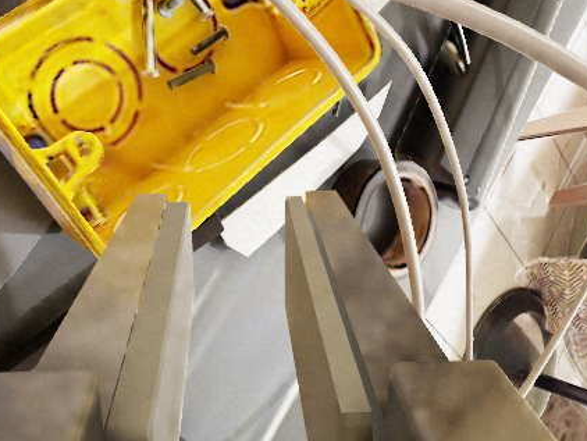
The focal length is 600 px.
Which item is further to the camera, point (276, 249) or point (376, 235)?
point (376, 235)

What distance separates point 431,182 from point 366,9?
102 mm

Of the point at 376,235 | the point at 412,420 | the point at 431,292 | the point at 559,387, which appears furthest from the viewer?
the point at 559,387

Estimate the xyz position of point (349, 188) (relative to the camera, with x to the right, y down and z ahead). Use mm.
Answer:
(21, -12, 230)

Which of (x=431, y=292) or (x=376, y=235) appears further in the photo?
(x=431, y=292)

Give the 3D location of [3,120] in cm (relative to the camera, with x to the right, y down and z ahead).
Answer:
(-6.0, -2.1, 11.8)

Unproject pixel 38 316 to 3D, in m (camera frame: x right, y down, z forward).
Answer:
(-0.076, 0.029, 0.173)

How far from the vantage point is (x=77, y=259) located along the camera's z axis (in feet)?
0.583

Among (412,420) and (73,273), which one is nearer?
(412,420)

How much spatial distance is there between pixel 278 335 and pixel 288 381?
0.021 meters

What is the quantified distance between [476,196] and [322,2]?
4.54 inches

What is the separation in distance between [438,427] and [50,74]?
6.14 inches

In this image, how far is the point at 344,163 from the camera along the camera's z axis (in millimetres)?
241

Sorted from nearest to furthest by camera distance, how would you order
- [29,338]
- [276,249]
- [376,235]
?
[29,338], [276,249], [376,235]

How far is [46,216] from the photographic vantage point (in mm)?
168

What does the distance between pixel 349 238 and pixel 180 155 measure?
128mm

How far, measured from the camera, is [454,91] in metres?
0.247

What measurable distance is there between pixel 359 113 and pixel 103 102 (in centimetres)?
8.0

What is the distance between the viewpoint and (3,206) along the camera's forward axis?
160mm

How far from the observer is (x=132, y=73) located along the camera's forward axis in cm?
17.4

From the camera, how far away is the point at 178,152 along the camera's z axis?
0.614ft

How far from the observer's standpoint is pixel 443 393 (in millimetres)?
35

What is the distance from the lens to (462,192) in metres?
0.241
